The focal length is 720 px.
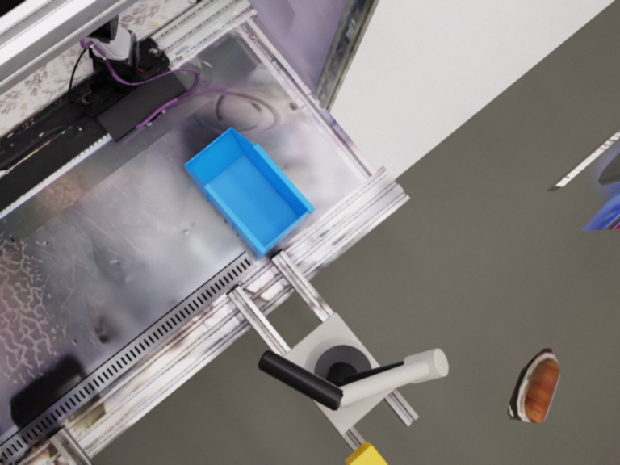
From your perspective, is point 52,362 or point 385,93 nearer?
point 52,362

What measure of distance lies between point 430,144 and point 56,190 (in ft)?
4.252

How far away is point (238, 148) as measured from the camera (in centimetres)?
147.5

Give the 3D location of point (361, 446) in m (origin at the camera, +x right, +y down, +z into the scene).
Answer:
(0.099, 0.414, 1.395)

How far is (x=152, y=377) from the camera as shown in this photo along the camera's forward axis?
142.3cm

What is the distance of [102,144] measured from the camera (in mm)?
1465

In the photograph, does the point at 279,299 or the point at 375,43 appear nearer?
the point at 279,299

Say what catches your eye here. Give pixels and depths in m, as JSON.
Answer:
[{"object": "blue container", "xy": [272, 210], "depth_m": 1.482}]

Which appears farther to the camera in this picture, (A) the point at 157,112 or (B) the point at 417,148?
(B) the point at 417,148

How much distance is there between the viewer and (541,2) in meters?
2.474

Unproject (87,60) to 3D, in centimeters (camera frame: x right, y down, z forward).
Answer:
(-45.8, -35.3, 148.9)

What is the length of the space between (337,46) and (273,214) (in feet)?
1.249

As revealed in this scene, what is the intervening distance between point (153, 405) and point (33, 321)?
28.4cm

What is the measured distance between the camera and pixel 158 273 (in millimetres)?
1441

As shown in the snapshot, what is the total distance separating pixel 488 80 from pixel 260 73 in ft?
3.741

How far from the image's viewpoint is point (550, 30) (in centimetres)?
246.3

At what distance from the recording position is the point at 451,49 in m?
2.410

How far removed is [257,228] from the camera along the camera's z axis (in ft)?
4.833
